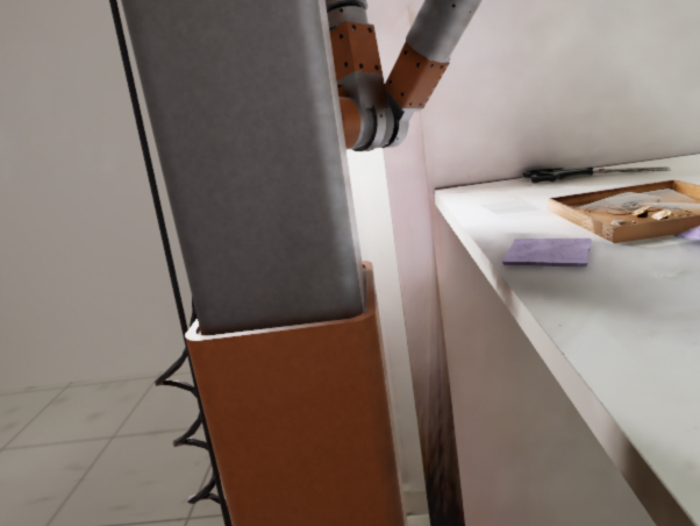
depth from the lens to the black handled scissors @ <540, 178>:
816 millimeters
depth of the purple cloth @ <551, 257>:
477 millimeters
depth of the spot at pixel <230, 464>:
392 millimeters
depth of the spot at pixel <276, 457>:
389 millimeters
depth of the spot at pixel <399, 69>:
615 millimeters
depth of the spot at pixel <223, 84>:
316 millimeters
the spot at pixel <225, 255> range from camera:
351 millimeters
